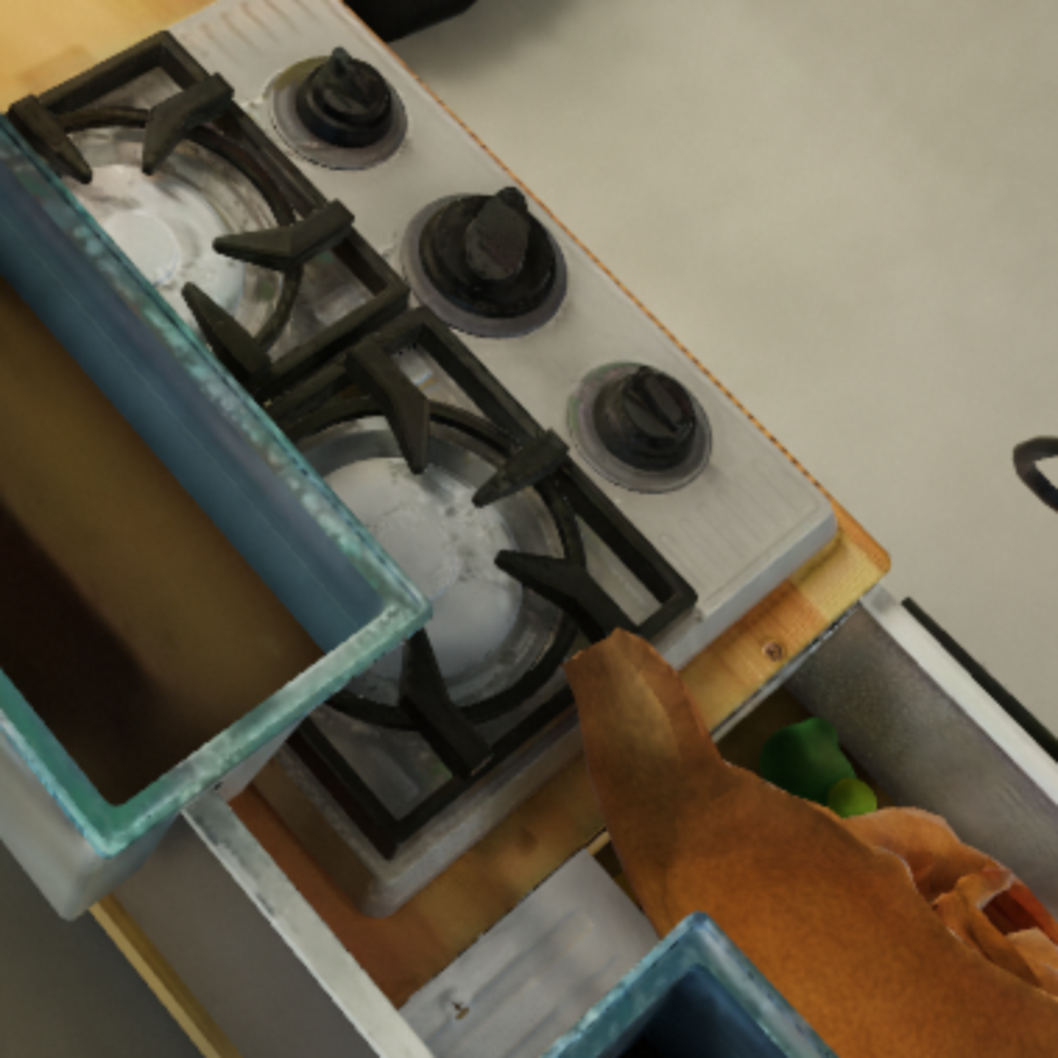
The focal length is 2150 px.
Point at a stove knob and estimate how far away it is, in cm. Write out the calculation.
Position in the image: (347, 93)
Opposite edges: (312, 69), (382, 139)
Span in the image = sqrt((382 - 312)^2 + (139 - 69)^2) = 99 px
Physical span ≈ 3.6 cm
Distance = focal length * physical span / span in the image = 2150 * 3.6 / 99 = 78.2 cm
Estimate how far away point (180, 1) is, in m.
0.82
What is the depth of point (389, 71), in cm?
80.0
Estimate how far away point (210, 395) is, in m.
0.53
